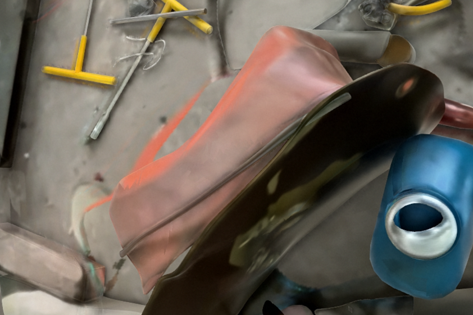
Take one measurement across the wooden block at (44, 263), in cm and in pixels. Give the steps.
Actual span ≈ 7.8 cm
Edges: (36, 283), (54, 242)
Span in pixels = √((54 - 36)² + (283 - 242)²) = 45 px
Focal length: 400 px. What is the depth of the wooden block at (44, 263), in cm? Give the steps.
Depth = focal length · actual span / span in pixels = 400 · 7.8 / 45 = 69.3 cm
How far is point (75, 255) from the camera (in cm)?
70.8
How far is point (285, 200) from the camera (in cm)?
33.5
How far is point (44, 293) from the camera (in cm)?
67.5
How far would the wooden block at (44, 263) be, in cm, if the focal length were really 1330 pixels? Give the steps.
Depth = focal length · actual span / span in pixels = 1330 · 7.8 / 45 = 230.5 cm
